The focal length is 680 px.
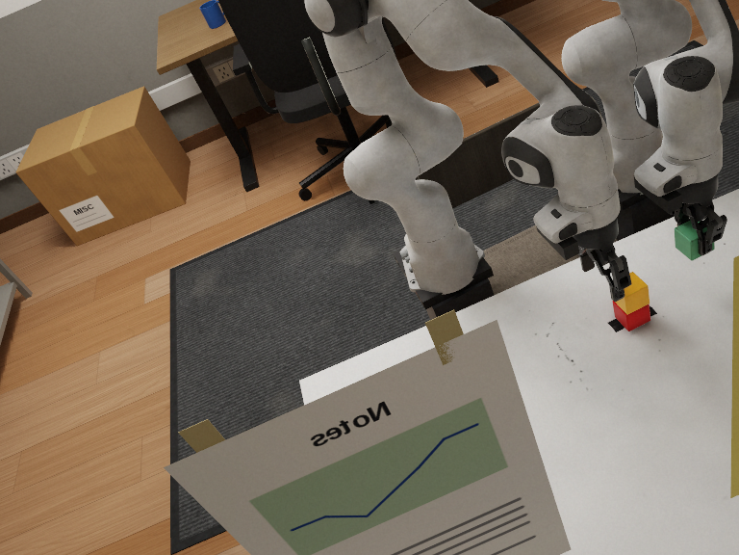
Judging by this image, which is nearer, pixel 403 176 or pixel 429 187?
pixel 403 176

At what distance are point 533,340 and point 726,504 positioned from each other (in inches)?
17.41

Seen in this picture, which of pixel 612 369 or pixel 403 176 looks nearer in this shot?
pixel 612 369

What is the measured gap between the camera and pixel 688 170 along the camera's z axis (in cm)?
103.1

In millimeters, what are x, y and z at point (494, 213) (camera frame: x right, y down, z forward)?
(486, -250, 2649)

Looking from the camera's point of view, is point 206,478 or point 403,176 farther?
point 403,176

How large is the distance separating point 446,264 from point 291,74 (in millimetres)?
1495

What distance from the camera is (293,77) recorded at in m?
2.671

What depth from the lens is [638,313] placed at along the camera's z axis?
1.217 meters

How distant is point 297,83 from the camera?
8.832 feet

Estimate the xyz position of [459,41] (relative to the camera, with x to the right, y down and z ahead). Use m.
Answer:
(0.134, -0.349, 1.011)

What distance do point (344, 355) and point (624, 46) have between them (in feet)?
4.644

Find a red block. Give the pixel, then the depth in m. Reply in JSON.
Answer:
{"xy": [629, 326], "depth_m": 1.229}

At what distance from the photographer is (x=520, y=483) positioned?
1.636 feet

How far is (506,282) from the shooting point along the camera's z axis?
1697 mm

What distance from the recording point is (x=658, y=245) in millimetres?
1366

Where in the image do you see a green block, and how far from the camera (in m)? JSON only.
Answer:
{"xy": [688, 245], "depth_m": 1.161}

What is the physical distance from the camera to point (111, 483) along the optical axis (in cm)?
232.8

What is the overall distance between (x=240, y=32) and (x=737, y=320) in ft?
7.734
